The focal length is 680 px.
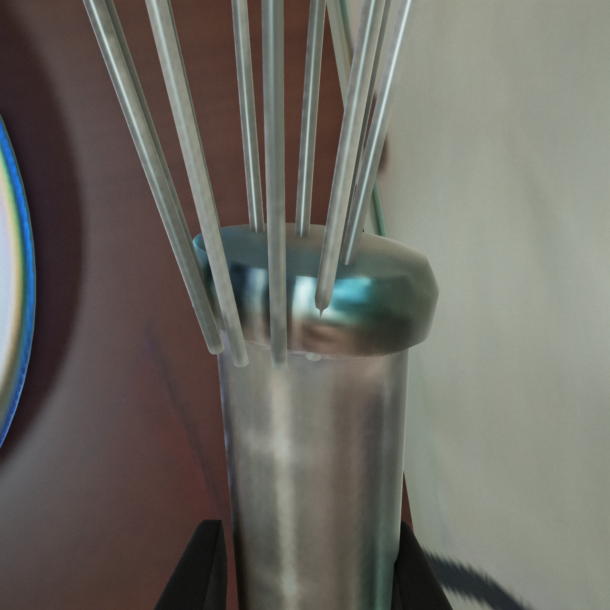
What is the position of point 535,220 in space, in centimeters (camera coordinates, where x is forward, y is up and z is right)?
(12.5, 1.5, 4.2)

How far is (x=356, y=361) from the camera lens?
0.07m

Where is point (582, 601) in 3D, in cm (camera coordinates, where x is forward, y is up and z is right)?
(15.3, -6.7, 6.3)

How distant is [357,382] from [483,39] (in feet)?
0.25

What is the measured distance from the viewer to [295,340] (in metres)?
0.07

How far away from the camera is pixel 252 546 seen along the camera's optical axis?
91 millimetres

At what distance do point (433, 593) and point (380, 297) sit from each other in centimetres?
4.2

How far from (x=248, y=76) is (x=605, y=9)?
2.07 inches

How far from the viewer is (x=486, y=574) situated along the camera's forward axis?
0.633 feet

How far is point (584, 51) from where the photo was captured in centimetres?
9.9

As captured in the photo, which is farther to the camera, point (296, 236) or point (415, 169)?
point (415, 169)

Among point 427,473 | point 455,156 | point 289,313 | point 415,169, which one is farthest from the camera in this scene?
point 427,473

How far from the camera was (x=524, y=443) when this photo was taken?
6.28 inches

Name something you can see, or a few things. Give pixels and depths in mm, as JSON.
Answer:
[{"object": "whisk", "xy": [300, 371], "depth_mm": 74}]

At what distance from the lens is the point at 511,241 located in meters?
0.14

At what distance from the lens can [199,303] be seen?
6.9 cm

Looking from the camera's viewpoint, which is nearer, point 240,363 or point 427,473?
point 240,363

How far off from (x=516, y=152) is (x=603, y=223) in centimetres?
2.2
